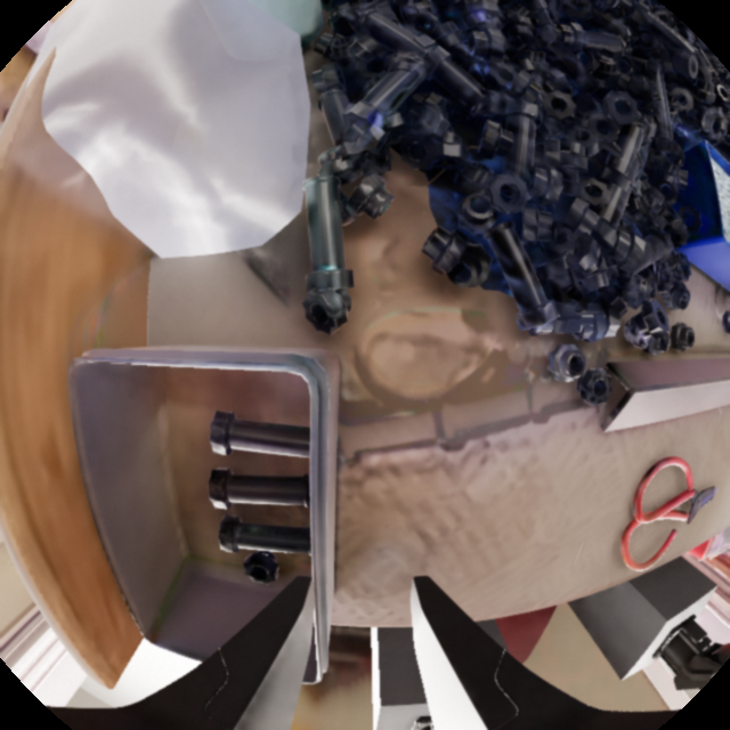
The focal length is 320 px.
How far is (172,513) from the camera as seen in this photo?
0.140m

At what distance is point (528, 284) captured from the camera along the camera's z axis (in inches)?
4.73

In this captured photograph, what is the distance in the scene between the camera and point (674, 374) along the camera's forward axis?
12.4 centimetres

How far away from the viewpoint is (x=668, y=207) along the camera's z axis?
0.380 feet

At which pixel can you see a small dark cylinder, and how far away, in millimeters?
[679, 333], 131 millimeters

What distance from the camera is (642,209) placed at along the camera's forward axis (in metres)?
0.113

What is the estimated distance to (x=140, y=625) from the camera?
0.295 ft

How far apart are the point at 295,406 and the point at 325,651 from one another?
0.110 meters

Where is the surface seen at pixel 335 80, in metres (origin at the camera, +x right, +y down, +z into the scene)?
(-0.014, -0.133, 0.109)

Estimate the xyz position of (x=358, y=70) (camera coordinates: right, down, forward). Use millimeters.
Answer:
(-3, -142, 109)

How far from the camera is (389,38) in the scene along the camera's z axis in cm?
9.2

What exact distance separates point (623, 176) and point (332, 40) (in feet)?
0.518

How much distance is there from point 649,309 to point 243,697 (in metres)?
0.183

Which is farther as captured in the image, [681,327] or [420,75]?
[681,327]

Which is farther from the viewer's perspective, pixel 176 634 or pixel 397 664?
pixel 397 664

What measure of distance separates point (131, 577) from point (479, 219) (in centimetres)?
21.9

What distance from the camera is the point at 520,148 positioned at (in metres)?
0.105

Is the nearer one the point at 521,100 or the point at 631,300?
the point at 521,100
